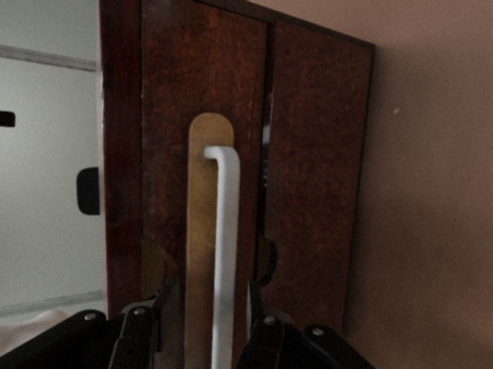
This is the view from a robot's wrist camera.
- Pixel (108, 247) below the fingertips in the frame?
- No.
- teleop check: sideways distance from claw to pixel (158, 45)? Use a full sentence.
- Centering the tool tip on pixel (158, 45) calls for a sideways translation of 3.1 centimeters to the left.
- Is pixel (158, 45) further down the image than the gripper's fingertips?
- No.
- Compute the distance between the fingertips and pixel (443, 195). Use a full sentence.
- From the fingertips, the distance to pixel (443, 195) comes to 16.9 centimeters.
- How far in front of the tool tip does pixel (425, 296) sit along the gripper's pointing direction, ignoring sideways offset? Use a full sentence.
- Along the gripper's pointing direction, pixel (425, 296) lies ahead of the fingertips by 4.0 centimeters.
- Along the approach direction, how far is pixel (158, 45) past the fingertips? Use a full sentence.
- For the fingertips to be even with pixel (158, 45), the arm must advance 0.9 centimeters.
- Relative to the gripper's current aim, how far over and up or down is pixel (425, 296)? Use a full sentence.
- The in-plane displacement between the gripper axis and pixel (425, 296) amounts to 15.1 centimeters to the right and 1.9 centimeters down.
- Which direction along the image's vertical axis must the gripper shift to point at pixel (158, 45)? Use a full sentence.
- For the jaws to point directly at pixel (158, 45), the camera frame direction is up.
